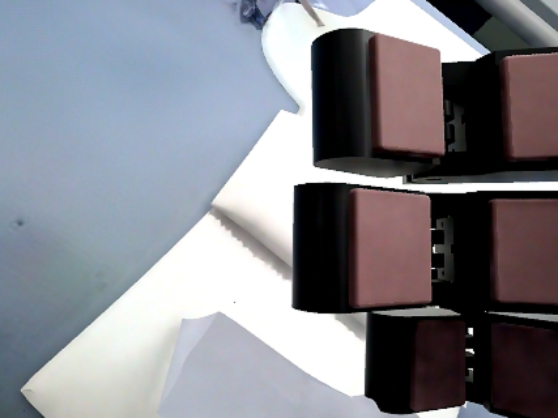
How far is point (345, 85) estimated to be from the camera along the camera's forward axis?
0.076 metres

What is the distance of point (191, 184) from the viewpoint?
0.760 ft

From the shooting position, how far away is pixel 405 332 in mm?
107

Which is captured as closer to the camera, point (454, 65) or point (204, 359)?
point (454, 65)

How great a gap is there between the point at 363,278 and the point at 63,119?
0.671 ft

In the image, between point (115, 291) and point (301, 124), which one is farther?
point (301, 124)

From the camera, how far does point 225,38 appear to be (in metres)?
0.311

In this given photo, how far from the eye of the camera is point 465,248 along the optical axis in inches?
3.88

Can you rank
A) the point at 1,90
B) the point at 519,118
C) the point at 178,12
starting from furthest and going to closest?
the point at 178,12 > the point at 1,90 > the point at 519,118

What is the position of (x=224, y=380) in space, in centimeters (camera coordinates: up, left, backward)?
(-5.6, 1.8, -12.5)

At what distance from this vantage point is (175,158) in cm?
23.5

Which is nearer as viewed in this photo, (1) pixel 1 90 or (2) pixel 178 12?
(1) pixel 1 90

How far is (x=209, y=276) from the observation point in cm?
20.6

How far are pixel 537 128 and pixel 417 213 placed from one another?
0.107ft

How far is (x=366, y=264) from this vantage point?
0.251 feet

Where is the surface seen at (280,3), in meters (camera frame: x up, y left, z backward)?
(0.189, -0.001, -0.357)

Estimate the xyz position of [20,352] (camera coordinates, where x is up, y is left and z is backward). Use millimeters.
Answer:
(-59, 107, -156)

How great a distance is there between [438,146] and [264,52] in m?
0.271

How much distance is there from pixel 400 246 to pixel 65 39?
0.827ft

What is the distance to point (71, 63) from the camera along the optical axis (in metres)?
0.233

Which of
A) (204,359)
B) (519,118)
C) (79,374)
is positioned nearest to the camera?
(519,118)

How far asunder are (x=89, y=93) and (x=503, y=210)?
0.227m

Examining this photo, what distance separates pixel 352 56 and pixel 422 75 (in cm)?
1.6
